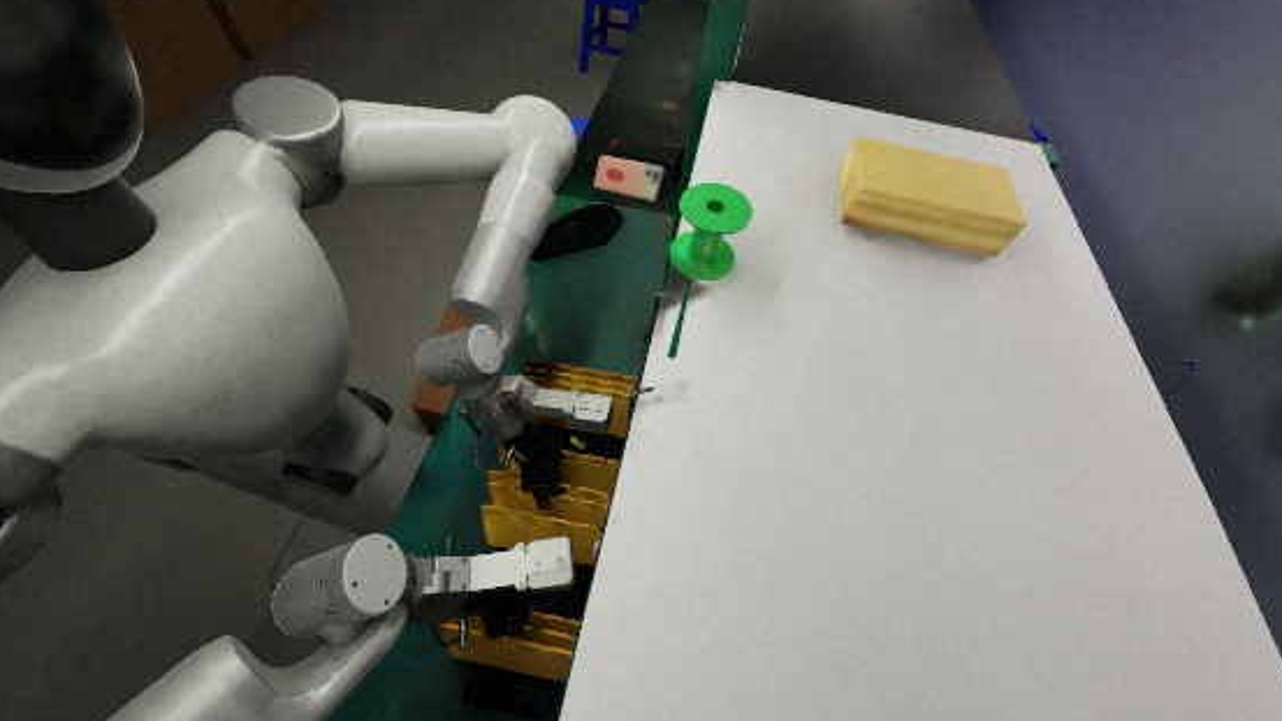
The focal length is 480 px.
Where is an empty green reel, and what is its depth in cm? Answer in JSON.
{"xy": [708, 263], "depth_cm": 49.4}
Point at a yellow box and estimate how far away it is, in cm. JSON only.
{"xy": [933, 200], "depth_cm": 49.3}
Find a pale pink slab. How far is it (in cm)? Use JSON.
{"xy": [624, 175], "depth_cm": 124.1}
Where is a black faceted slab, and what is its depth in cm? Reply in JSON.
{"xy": [603, 219], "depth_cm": 116.9}
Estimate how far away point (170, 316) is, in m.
0.389
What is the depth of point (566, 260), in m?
1.123
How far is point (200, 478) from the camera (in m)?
1.568
